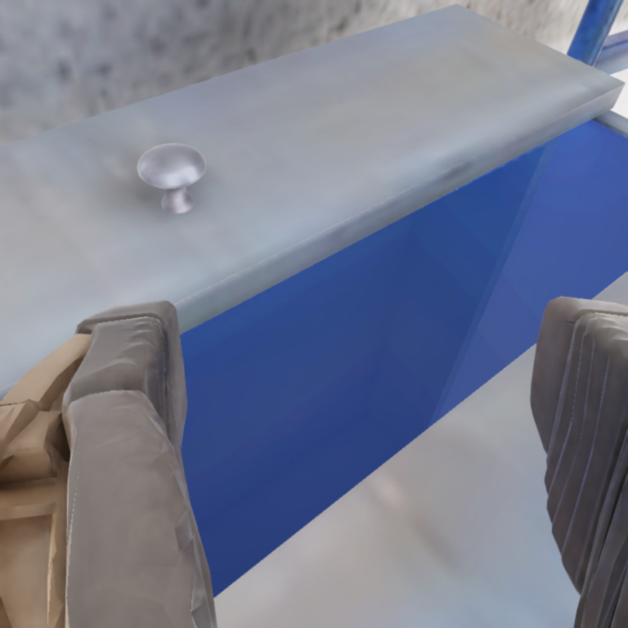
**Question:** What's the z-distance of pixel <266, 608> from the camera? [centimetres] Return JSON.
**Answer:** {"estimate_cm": 14.9}

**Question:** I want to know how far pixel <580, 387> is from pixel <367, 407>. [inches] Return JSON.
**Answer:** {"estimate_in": 27.8}

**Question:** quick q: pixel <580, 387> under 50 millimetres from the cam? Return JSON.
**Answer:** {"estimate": false}

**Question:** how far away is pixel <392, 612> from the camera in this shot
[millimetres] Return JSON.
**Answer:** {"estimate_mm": 150}

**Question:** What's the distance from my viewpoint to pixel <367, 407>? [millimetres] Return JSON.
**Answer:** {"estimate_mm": 777}

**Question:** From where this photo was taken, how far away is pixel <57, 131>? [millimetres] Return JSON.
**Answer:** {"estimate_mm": 292}

